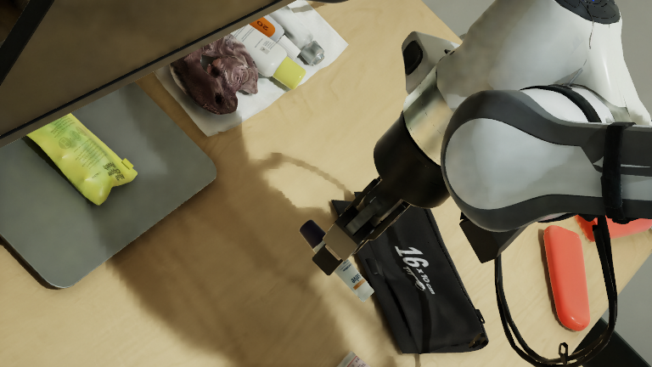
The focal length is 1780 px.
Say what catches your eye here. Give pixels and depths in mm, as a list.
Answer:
- yellow packet [63, 138]: 1488 mm
- purple scrunchie [192, 79]: 1632 mm

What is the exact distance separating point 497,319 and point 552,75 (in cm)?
44.0

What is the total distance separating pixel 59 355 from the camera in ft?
4.534

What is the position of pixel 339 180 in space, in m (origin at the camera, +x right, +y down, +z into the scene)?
(0.013, -0.003, 1.698)

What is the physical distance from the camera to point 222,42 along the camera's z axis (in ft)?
5.552

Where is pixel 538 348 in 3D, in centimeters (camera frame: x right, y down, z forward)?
(20.4, 15.9, 170.9)

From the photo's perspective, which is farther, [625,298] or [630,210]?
[625,298]

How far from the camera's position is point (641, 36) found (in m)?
2.687

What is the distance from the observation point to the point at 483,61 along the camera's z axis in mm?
1329

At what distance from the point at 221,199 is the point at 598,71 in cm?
42.7

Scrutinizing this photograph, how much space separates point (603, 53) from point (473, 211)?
15.6cm

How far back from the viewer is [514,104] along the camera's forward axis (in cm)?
123.3

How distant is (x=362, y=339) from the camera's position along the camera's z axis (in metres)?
1.581

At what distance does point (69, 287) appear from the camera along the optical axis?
1.429m

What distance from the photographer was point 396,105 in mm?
1821

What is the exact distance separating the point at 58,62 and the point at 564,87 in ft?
1.190

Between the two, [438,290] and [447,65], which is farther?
[438,290]

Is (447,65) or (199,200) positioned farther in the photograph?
(199,200)
